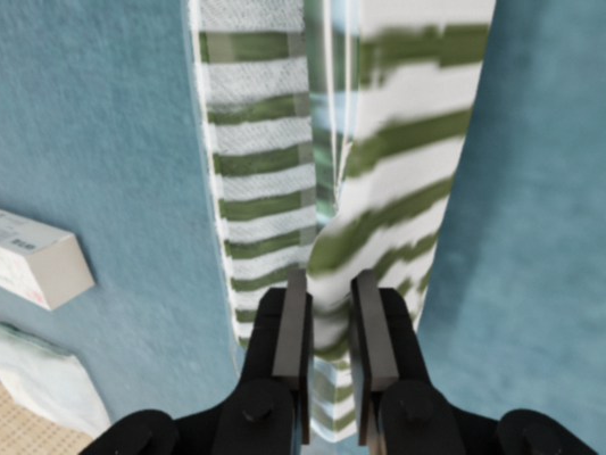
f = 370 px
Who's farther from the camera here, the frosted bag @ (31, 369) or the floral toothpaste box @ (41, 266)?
the frosted bag

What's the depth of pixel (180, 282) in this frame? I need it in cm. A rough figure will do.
30 centimetres

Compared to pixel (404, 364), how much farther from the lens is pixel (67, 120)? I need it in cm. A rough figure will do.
20 centimetres

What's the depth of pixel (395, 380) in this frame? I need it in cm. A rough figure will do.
7 centimetres

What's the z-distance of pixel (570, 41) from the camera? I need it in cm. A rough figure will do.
12 centimetres

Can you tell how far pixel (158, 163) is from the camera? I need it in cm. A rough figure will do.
25 centimetres

